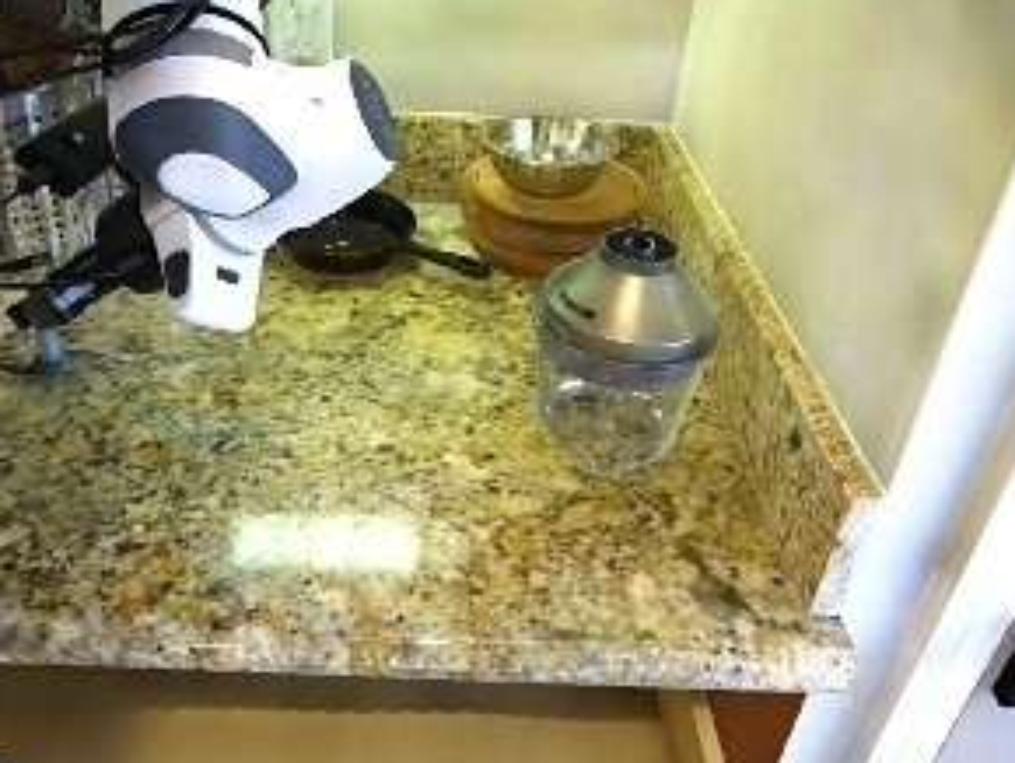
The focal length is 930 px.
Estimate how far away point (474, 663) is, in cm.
56.7
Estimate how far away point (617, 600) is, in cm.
60.0
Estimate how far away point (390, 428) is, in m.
0.74
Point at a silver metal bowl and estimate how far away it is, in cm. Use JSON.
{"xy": [544, 152], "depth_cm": 98.7}
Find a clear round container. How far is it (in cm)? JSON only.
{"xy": [586, 393], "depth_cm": 65.8}
